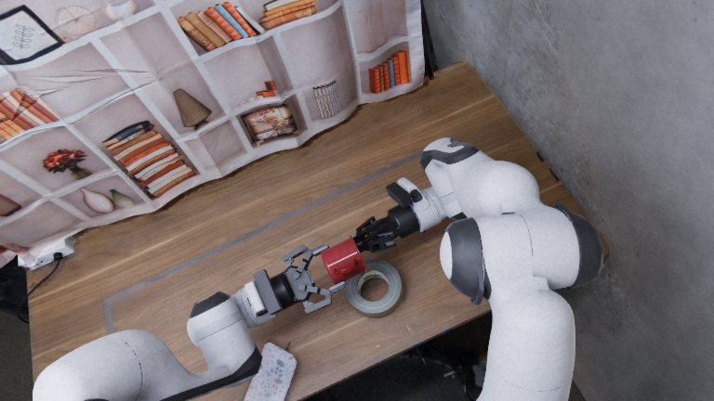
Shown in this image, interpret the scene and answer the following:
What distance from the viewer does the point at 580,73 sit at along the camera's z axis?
1.06 m

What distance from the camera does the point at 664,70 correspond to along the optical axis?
0.83 meters

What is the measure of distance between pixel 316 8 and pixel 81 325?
1.04m

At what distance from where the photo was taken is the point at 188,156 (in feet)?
4.47

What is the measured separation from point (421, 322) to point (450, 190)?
14.32 inches

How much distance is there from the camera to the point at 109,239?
1472 millimetres

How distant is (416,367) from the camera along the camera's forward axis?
2000mm

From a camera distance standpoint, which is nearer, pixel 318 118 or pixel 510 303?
pixel 510 303

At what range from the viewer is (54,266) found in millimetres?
1455

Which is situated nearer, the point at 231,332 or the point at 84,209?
the point at 231,332

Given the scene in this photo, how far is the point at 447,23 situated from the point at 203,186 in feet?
3.11

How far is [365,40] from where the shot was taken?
130.1 centimetres

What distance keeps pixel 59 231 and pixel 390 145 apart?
0.97 meters

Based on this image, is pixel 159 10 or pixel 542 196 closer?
pixel 159 10

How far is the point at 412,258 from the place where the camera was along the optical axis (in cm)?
129.9

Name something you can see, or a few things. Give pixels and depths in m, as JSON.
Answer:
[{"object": "red cup", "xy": [336, 260], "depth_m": 1.061}, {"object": "white power strip", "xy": [53, 253], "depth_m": 1.432}]

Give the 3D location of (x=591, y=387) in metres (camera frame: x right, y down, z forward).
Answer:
(0.816, 0.651, 1.734)

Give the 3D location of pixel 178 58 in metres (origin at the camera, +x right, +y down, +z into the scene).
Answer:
(-0.400, -0.317, 1.116)
